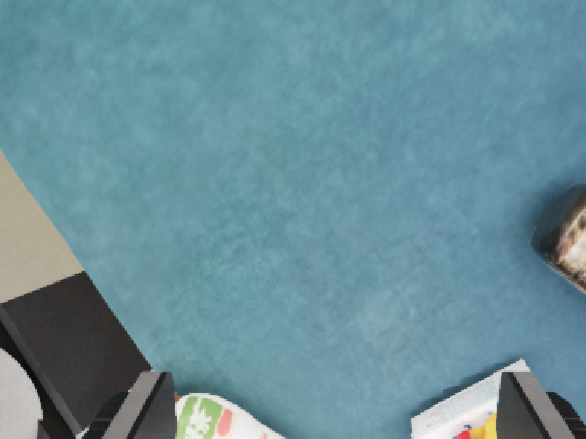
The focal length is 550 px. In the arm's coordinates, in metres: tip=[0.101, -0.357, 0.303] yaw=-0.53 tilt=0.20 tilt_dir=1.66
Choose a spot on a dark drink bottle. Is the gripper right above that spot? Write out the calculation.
Dark drink bottle: at (585, 232)
Going straight down, the gripper lands at: (374, 230)
Gap right in the image ≈ 0.144 m
Gap up in the image ≈ 0.010 m
Image right, in the arm's axes = (cos(yaw), sin(yaw)) = (cos(-0.53), sin(-0.53)) = (0.863, -0.506)
Image up, in the arm's axes = (-sin(yaw), cos(yaw)) = (0.506, 0.863)
Move = gap right · image right + gap up · image up = 0.144 · (0.863, -0.506) + 0.010 · (0.506, 0.863) = (0.129, -0.064) m
Goal = tip + move = (0.101, -0.357) + (0.129, -0.064) = (0.230, -0.421) m
Length of the move = √(0.129² + (-0.064)²) = 0.144 m
Lined up (within 0.02 m)? 0.144 ≥ 0.02, so no
